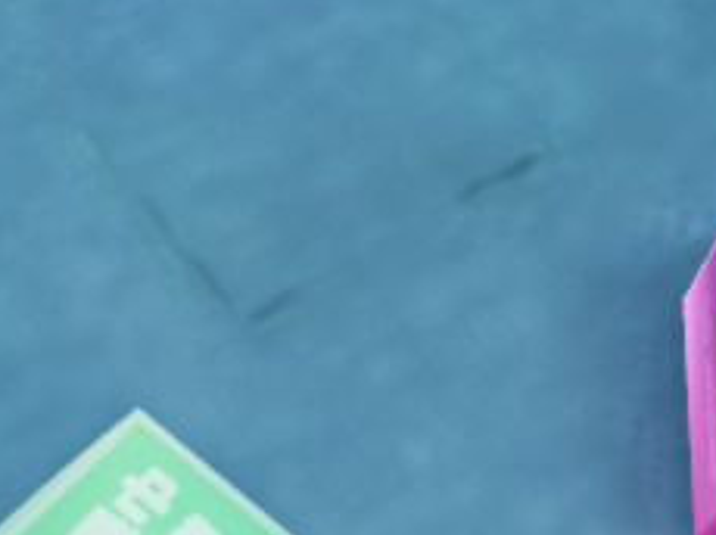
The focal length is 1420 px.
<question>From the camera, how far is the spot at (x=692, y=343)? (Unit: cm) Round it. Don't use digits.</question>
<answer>thirty-six centimetres</answer>
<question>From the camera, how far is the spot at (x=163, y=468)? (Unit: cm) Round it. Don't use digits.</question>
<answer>thirty-four centimetres</answer>
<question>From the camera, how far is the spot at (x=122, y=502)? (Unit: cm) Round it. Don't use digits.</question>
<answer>thirty-three centimetres</answer>
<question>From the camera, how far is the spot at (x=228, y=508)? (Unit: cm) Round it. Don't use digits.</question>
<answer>thirty-four centimetres</answer>
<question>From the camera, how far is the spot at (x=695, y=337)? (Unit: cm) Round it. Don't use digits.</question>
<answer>thirty-six centimetres</answer>
